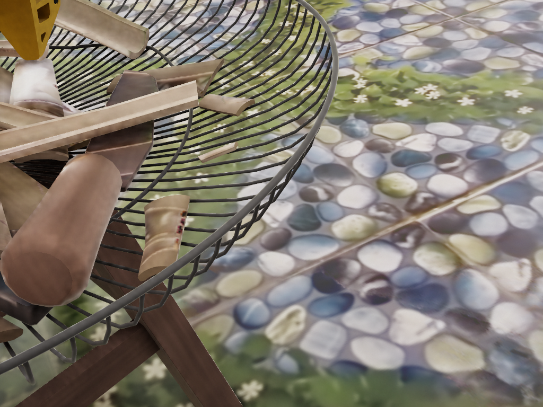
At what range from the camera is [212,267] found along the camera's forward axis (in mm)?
698

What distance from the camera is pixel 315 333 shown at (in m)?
0.612

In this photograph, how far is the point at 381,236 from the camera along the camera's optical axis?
0.712 metres

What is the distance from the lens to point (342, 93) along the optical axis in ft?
3.213

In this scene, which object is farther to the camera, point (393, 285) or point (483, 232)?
point (483, 232)

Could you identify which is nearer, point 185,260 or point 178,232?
point 185,260

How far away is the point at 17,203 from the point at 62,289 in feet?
0.389

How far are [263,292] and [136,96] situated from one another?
0.302 meters

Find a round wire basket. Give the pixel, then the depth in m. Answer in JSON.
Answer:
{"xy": [11, 362], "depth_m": 0.195}

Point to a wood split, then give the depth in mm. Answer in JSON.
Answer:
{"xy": [74, 15], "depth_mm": 511}

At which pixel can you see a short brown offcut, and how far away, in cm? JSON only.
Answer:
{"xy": [237, 103], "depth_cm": 39.3}

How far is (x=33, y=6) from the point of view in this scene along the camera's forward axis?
14.64 inches

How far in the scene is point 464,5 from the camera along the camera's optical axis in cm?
120.5

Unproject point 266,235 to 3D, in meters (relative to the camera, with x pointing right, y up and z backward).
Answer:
(-0.006, -0.036, -0.733)

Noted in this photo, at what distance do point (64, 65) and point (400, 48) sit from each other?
70.7cm

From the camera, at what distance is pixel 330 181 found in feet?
2.635

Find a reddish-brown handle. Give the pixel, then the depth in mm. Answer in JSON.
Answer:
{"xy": [85, 207], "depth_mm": 273}

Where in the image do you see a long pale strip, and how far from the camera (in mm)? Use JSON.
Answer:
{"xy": [18, 141], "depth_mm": 353}

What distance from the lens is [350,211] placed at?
753 millimetres

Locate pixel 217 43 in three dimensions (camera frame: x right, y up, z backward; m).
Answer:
(-0.097, 0.289, -1.174)

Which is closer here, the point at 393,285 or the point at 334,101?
the point at 393,285

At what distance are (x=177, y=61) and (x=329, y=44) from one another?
2.639 feet
